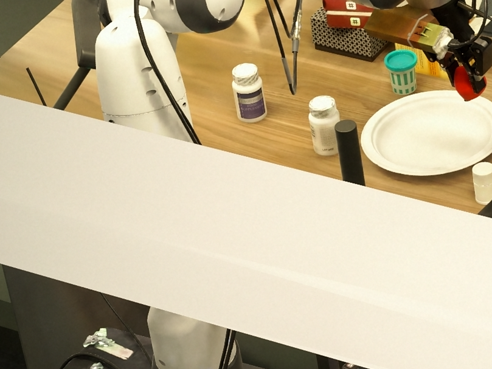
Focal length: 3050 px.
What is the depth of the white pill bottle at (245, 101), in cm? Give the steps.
Physical span ≈ 4.5 cm
Endpoints: (235, 103), (264, 98)
Apparent span = √((264 − 235)² + (103 − 98)²) = 29 px
Distance from the camera = focal length × physical span / apparent span = 3050 × 4.5 / 29 = 473.3 cm
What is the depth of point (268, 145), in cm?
463.5
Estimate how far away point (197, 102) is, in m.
4.753
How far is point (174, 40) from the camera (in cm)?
391.8
